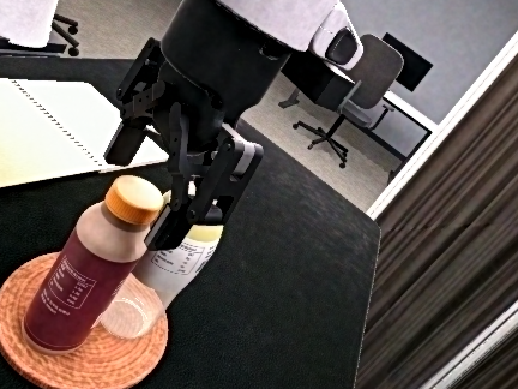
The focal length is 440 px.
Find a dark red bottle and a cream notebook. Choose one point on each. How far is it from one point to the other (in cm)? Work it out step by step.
Dark red bottle: at (83, 256), depth ≈ 31.5 cm
Cream notebook: at (59, 129), depth ≈ 61.9 cm
Offset in the image plane ≈ 20.6 cm
Depth offset = 61.9 - 31.5 = 30.4 cm
Total distance = √(offset in the image plane² + depth offset²) = √(20.6² + 30.4²) = 36.7 cm
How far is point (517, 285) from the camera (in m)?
1.071
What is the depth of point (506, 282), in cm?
108.9
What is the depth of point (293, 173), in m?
1.041
